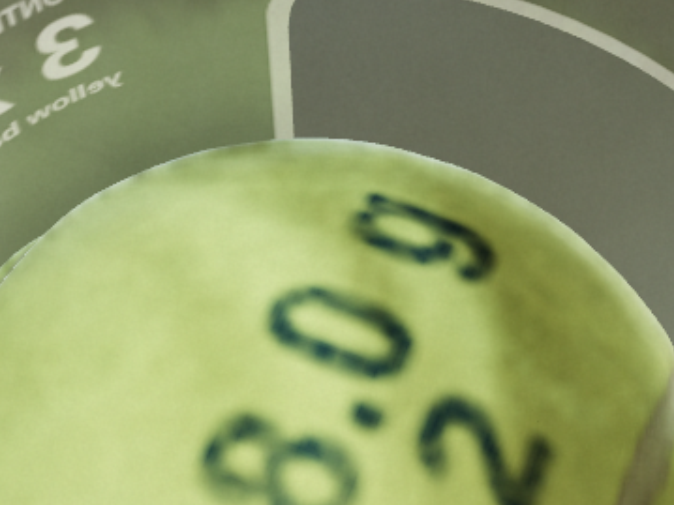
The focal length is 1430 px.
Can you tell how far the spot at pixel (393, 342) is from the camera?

Around 8.8 centimetres

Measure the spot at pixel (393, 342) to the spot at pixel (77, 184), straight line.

Around 4.3 centimetres

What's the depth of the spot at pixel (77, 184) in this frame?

Around 12.0 centimetres

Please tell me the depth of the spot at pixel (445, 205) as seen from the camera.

Around 9.8 centimetres

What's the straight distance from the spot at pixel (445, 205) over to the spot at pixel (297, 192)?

Around 1.0 centimetres

